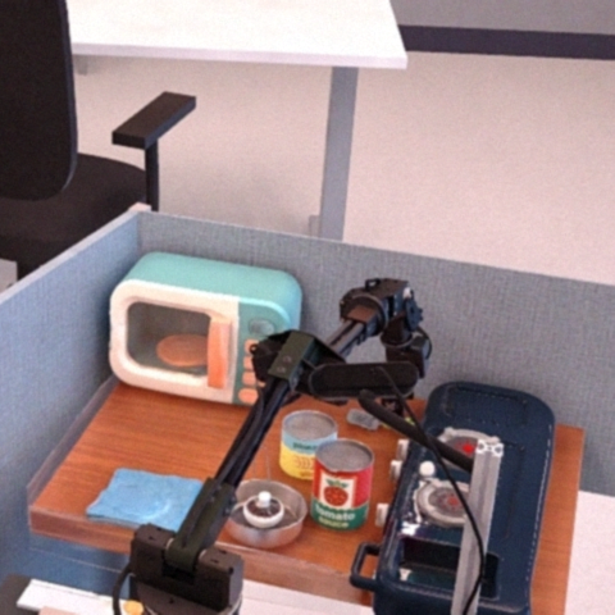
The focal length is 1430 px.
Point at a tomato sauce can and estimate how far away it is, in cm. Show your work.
Pixel: (342, 463)
Opposite edges: (337, 530), (346, 439)
Size in pixels = sqrt((346 - 337)^2 + (530 - 439)^2) = 91 px
True size ≈ 10.3 cm
Distance from the camera = focal length * true size / size in pixels = 1430 * 10.3 / 91 = 161.9 cm
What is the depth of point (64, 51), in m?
2.525
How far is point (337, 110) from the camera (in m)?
3.514
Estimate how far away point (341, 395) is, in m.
1.197
